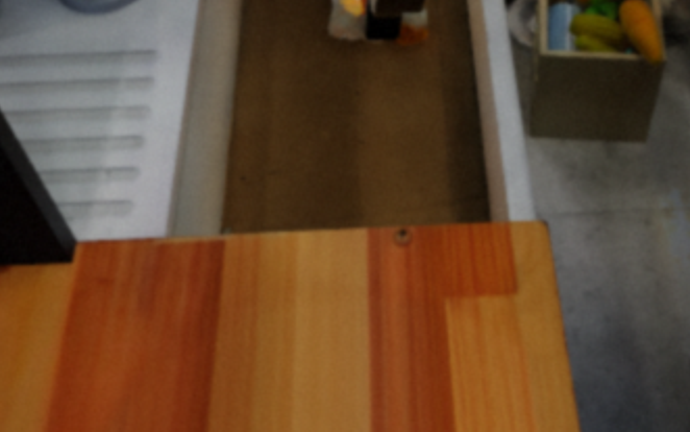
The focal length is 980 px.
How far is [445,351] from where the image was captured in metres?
0.381

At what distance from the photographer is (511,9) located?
1.276m

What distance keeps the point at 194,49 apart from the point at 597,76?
67.7cm

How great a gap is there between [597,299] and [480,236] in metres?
0.661

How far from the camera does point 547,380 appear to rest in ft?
1.216

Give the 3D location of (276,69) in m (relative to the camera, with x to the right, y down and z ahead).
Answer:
(-0.042, -0.090, 0.606)

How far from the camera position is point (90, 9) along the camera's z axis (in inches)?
19.78

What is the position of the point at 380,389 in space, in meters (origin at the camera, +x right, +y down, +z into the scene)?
(0.014, 0.065, 0.374)

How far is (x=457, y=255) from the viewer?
406mm

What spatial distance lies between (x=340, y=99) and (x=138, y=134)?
0.518ft

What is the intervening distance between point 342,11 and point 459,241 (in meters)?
0.229

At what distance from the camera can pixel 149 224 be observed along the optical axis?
1.403 ft

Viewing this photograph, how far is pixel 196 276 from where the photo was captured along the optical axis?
16.13 inches

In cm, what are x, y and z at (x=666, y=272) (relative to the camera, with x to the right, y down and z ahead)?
(34.7, 6.1, 104.3)

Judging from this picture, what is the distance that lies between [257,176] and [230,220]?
1.21 inches

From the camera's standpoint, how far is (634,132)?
1.133 m

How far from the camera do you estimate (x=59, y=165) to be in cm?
45.0
